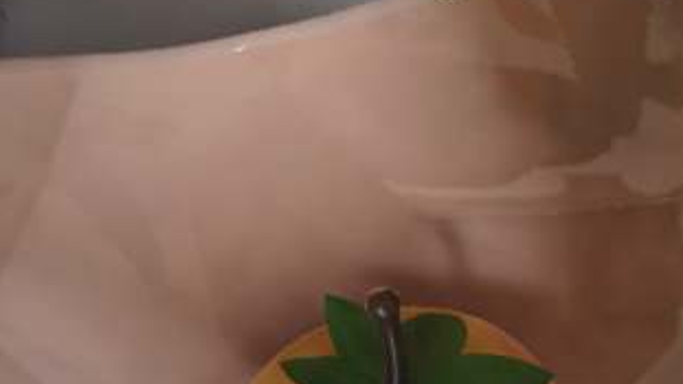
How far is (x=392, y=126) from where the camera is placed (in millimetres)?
78

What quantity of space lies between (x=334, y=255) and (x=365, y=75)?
1.65 inches

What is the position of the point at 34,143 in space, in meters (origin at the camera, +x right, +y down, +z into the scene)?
(-0.032, -0.005, 0.072)

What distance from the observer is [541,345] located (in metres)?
0.119

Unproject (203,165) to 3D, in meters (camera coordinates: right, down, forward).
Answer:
(-0.017, -0.003, 0.082)

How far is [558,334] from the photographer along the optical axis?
11.7 cm

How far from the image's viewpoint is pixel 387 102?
7.4cm

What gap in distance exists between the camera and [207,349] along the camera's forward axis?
11.4cm

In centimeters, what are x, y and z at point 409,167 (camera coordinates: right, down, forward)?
(1.0, -0.3, 8.7)

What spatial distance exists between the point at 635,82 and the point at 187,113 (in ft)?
0.165

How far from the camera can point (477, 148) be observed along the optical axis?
8.1 centimetres

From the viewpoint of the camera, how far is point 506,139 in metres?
0.078

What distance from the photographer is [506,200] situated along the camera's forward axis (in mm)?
94

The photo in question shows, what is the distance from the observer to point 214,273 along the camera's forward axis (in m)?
0.101
